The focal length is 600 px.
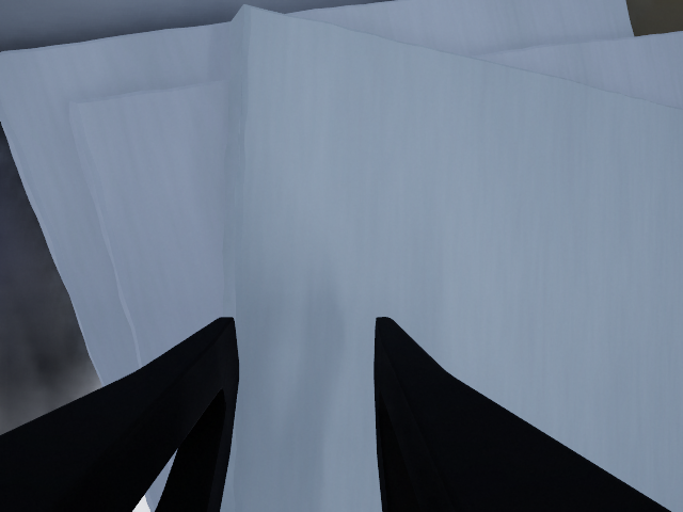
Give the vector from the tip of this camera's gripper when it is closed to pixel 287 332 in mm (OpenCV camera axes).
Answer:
(-5, -1, 10)

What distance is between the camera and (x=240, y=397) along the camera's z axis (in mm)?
125

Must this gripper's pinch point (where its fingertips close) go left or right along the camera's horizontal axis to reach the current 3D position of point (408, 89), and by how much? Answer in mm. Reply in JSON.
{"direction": "right", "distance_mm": 23}

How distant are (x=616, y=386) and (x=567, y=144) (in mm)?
71

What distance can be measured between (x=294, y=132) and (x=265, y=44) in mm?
20

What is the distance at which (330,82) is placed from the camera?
13.5cm

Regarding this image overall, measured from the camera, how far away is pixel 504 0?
18.5 cm

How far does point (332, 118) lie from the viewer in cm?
13.5

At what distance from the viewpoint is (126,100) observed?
126 millimetres

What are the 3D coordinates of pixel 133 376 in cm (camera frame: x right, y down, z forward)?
(-2.8, 1.6, 8.1)

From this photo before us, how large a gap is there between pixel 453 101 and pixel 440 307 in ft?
0.169

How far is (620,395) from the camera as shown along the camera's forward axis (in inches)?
6.81

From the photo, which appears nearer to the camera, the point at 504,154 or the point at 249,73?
the point at 249,73

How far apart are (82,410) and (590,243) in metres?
0.143

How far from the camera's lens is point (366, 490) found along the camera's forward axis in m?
0.137

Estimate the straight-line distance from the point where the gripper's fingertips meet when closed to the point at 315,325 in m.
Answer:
0.013

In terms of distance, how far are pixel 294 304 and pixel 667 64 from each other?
0.521 feet

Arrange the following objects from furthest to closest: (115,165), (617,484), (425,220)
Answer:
1. (425,220)
2. (115,165)
3. (617,484)

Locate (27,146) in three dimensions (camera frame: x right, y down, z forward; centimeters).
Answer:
(-6.7, -2.3, 12.7)

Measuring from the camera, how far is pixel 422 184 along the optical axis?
145mm

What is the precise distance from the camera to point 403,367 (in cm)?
8.4

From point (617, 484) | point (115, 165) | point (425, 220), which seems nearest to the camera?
point (617, 484)

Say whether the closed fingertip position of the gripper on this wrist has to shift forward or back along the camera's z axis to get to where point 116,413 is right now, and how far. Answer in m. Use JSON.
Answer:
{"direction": "back", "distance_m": 0.051}

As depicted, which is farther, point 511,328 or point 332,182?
point 511,328

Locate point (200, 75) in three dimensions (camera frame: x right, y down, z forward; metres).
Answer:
(-0.034, -0.043, 0.143)

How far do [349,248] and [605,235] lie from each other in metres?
0.082

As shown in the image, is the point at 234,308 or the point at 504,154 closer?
the point at 234,308
